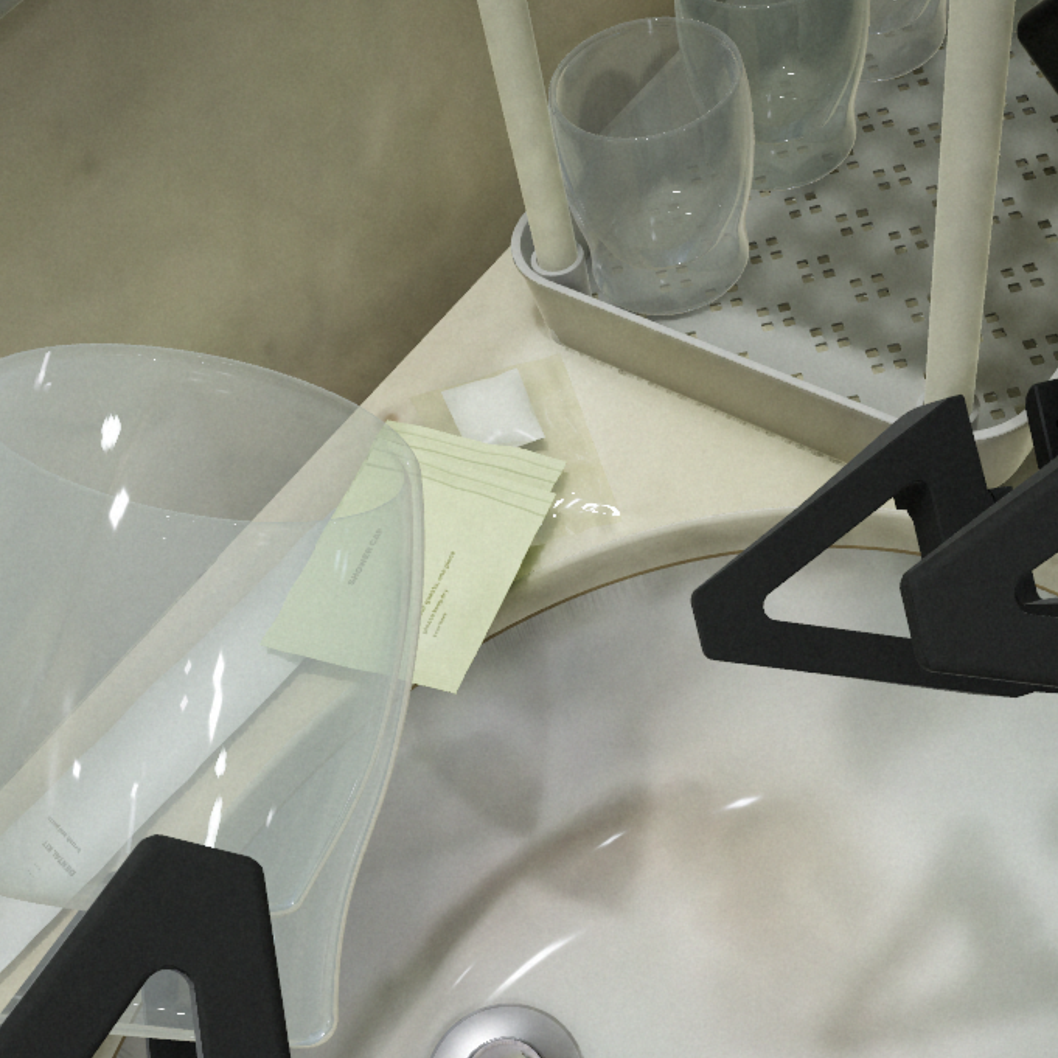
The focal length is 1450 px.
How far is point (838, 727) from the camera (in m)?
0.57
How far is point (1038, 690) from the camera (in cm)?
32.2
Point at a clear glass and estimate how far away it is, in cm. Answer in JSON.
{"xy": [146, 619], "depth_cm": 17.3}
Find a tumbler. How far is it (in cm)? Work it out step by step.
Location: (667, 230)
Opposite edges: (633, 20), (691, 310)
Apparent span = sqrt((691 - 633)**2 + (310 - 20)**2) = 296 px
Physical span ~ 10.3 cm
Depth = focal length * physical span / apparent span = 1450 * 10.3 / 296 = 50.5 cm
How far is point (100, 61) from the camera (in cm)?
40.5
